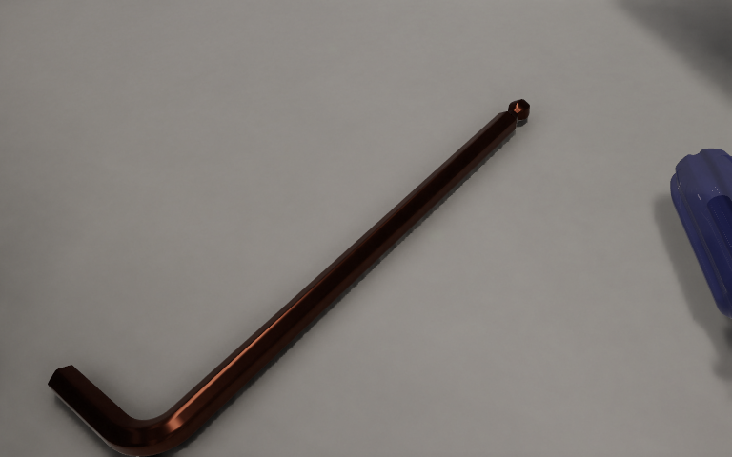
**Is the brown thin hex key at column 231, row 379 or pixel column 78, row 328 the nearer one?**
The brown thin hex key at column 231, row 379

**distance camera pixel column 195, row 371
In cm, please.**
14.4 cm

**Give me the depth of pixel column 319, row 18. In cm, please.**
26.5 cm

